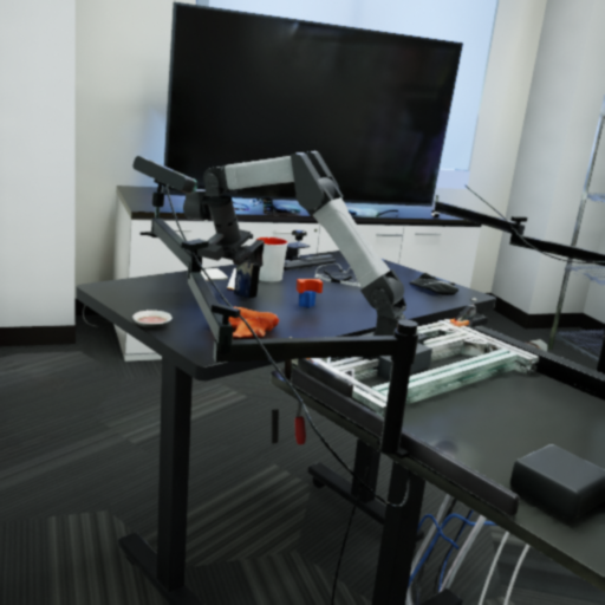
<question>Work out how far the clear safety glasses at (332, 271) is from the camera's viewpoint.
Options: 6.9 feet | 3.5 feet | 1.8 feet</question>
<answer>6.9 feet</answer>
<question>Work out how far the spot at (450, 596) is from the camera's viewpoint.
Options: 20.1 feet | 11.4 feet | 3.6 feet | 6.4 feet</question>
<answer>6.4 feet</answer>
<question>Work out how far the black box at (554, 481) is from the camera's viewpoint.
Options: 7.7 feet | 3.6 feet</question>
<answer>3.6 feet</answer>
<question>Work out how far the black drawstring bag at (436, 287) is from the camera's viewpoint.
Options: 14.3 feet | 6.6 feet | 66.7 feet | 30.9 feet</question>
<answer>6.6 feet</answer>
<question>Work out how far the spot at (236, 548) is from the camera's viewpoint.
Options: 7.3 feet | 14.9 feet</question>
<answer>7.3 feet</answer>
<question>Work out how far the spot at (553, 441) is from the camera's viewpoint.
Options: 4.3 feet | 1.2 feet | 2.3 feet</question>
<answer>4.3 feet</answer>
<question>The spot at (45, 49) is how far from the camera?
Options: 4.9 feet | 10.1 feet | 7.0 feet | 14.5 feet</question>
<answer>10.1 feet</answer>
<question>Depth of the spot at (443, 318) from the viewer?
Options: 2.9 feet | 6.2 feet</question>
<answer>6.2 feet</answer>
